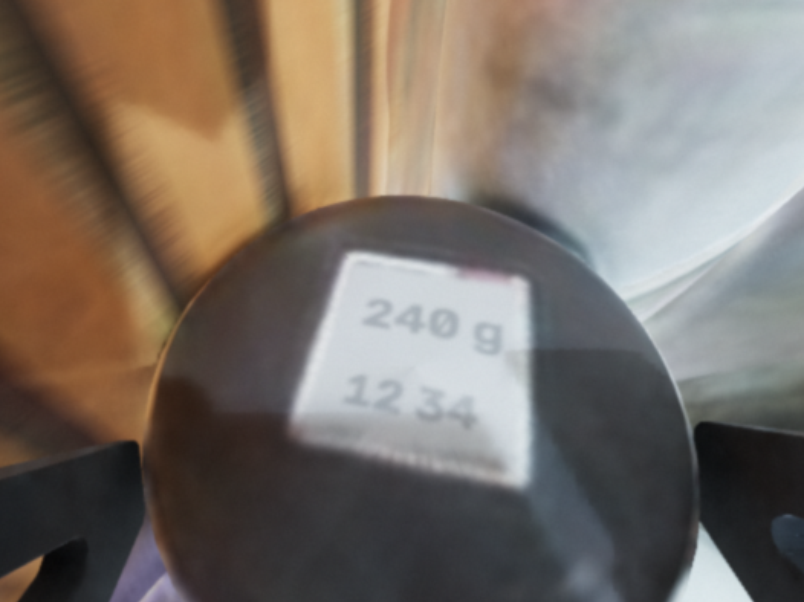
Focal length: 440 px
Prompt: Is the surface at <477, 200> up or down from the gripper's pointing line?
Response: Up.

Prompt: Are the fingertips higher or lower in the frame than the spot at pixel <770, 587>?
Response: Higher.

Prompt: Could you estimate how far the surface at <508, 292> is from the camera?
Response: 79mm.

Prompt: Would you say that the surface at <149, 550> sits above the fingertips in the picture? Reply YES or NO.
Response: NO.

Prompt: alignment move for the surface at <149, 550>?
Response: Left: 52mm and down: 28mm.

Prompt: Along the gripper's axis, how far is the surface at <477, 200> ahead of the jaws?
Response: 35mm.

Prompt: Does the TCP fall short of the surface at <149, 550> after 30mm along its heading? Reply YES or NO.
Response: NO.

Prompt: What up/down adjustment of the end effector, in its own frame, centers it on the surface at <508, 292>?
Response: Up: 27mm.

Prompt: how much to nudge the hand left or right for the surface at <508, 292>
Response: Right: 17mm.

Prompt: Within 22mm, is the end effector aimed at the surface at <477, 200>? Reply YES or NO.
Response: NO.

